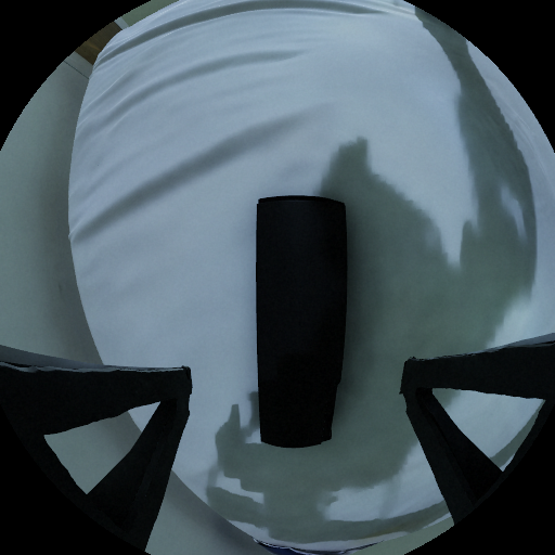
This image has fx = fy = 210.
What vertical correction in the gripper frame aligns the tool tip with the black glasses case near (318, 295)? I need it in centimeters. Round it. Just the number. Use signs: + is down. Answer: -3
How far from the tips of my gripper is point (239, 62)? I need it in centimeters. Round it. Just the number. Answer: 27
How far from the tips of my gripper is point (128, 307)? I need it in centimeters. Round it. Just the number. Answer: 17
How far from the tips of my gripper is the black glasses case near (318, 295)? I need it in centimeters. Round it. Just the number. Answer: 5
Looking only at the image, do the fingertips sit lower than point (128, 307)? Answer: yes
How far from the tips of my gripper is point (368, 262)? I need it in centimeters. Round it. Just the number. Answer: 10
